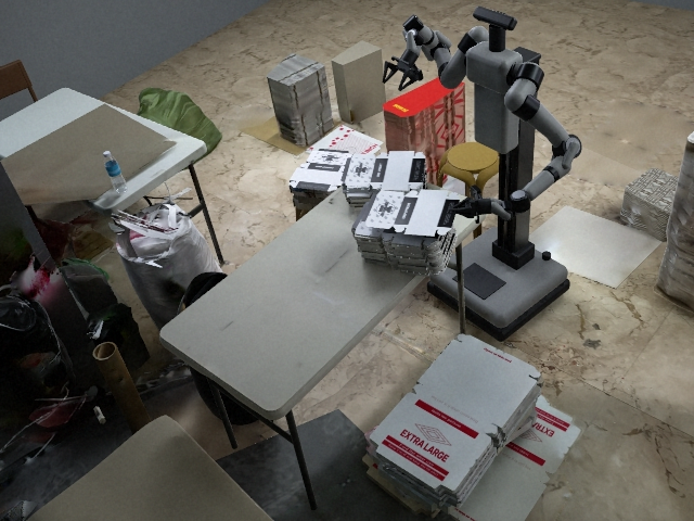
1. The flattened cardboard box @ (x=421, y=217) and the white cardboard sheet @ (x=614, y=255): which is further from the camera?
The white cardboard sheet
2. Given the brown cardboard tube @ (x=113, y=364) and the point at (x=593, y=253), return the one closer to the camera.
The brown cardboard tube @ (x=113, y=364)
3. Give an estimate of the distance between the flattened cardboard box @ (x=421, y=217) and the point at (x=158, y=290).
About 1.30 m
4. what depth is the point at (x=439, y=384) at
About 2.74 m
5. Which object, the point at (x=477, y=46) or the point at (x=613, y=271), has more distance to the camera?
The point at (x=613, y=271)
